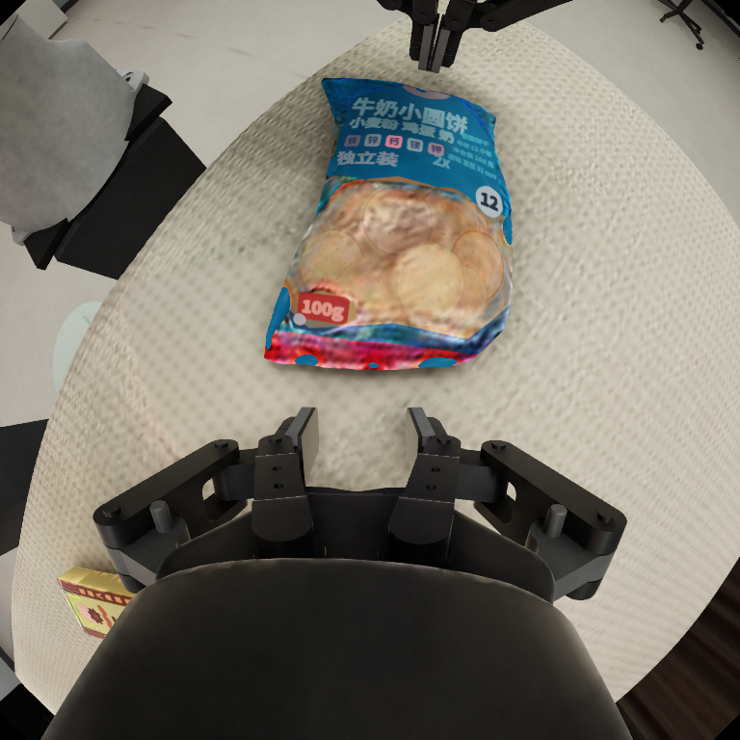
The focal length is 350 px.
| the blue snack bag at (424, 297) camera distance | 14.3 cm |
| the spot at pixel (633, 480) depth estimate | 18.4 cm |
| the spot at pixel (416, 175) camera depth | 14.3 cm |
